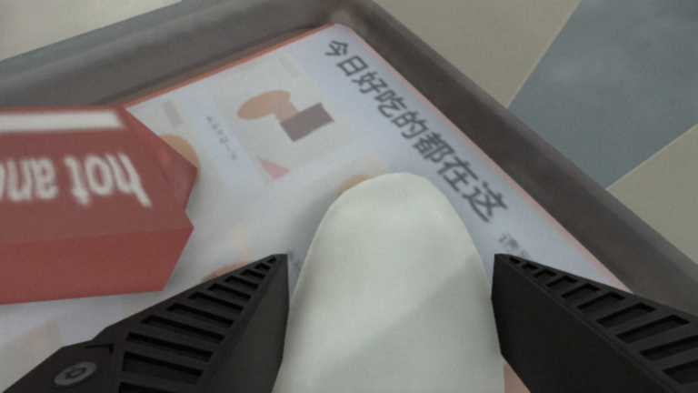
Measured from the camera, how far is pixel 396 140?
6.03 inches

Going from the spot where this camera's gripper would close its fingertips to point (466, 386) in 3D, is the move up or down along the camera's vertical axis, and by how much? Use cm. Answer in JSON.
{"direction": "down", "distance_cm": 1.9}

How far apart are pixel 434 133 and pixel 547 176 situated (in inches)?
2.07

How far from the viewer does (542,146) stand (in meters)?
0.132

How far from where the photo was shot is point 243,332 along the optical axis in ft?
0.182

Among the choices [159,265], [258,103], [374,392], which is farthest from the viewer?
[258,103]

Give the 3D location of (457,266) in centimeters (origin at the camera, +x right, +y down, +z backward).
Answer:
(3.3, 2.1, -9.5)

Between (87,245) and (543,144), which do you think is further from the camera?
(543,144)

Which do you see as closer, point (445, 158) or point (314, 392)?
point (314, 392)

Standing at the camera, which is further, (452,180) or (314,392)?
(452,180)

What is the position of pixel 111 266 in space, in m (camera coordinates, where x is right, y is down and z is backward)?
(-0.079, 0.023, -0.103)

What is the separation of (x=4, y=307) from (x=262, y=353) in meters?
0.119

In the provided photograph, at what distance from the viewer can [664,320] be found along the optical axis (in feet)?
0.197

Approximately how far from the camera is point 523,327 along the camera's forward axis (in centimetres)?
7.8

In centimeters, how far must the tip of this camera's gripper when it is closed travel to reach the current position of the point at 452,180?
6.6

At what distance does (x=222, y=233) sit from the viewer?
0.130m

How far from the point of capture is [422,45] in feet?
0.533

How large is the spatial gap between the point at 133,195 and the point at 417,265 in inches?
3.46

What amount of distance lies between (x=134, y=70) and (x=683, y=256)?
0.844 ft

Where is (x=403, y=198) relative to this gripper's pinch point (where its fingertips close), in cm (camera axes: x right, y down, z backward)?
(0.6, -2.9, -0.6)

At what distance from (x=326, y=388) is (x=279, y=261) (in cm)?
3.5

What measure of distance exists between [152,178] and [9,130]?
0.045m

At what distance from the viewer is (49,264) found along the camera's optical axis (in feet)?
0.326

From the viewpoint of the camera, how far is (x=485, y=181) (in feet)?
0.466

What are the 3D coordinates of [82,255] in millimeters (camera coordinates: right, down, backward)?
(-83, 18, -97)

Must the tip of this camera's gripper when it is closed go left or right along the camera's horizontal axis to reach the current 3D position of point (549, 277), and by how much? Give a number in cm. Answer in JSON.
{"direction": "right", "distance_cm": 3.7}

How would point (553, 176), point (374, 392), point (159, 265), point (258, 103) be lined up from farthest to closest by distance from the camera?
point (258, 103), point (553, 176), point (159, 265), point (374, 392)
